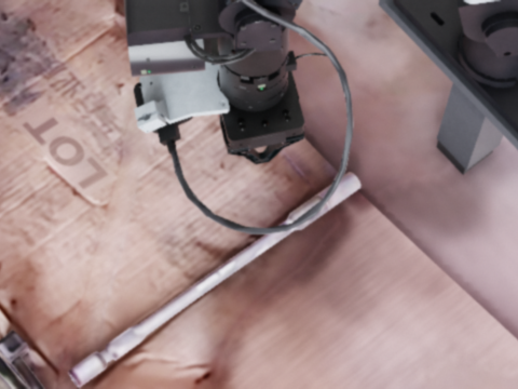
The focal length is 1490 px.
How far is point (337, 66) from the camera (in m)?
1.095
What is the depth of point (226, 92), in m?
1.231
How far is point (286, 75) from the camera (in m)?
1.221
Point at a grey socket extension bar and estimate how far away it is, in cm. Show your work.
Position in the image: (142, 330)
Opposite edges: (72, 380), (357, 177)
Span in pixels = √((357 − 72)² + (380 − 177)²) = 350 px
Real span ≈ 31.7 cm
Depth = focal length × real span / span in pixels = 1490 × 31.7 / 350 = 135.0 cm
